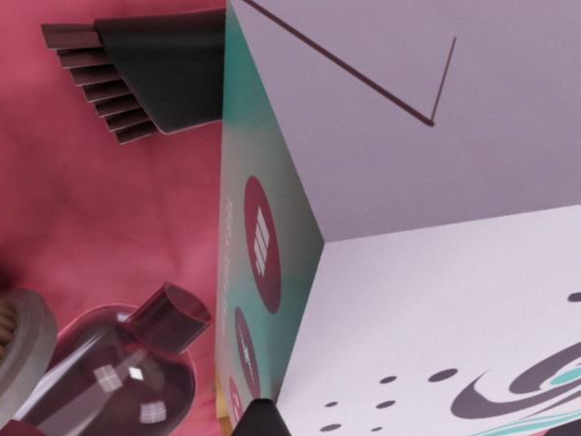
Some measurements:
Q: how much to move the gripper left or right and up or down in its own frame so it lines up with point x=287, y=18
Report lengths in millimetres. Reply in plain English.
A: Aligning the claw with point x=287, y=18 in the tool frame takes 5 mm to the right and 80 mm up.
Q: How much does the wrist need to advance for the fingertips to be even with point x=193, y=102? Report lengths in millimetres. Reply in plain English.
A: Along where the gripper points, the separation between its tips and point x=193, y=102 is 30 mm.
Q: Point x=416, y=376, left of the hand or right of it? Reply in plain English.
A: In the photo, point x=416, y=376 is found to the right of the gripper.
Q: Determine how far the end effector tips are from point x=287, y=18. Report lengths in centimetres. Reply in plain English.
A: Right now, point x=287, y=18 is 8.1 cm from the gripper tips.
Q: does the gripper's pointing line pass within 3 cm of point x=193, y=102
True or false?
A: false
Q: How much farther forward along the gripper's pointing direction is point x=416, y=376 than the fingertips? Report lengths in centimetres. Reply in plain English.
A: In the gripper's forward direction, the gap from the tips to point x=416, y=376 measures 0.5 cm.
